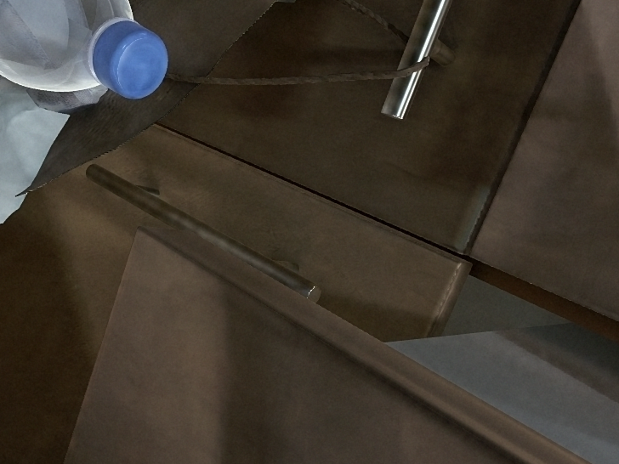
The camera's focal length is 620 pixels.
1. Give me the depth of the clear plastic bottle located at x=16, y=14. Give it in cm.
The depth is 27.7 cm.
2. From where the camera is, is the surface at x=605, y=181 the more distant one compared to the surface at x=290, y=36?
No.
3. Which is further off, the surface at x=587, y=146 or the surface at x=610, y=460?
The surface at x=587, y=146 is the more distant one.
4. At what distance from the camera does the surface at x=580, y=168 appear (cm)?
Depth: 27.7 cm.
